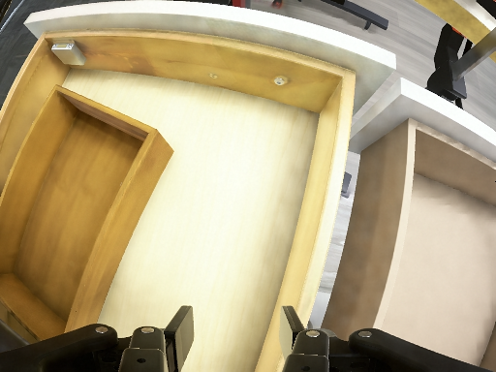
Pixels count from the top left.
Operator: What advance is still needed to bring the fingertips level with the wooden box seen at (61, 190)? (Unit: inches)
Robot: approximately 4.4 inches
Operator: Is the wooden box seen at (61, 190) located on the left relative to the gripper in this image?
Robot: yes
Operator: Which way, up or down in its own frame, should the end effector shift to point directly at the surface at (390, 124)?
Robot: up
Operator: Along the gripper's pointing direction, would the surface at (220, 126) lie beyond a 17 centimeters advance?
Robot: no
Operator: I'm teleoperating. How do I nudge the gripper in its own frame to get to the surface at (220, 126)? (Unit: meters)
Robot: left by 0.024 meters, up by 0.156 meters, forward by 0.126 meters
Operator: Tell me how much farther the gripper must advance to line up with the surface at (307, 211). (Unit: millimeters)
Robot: approximately 93 millimeters
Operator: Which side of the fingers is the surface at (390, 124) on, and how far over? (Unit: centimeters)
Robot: right by 15.3 centimeters
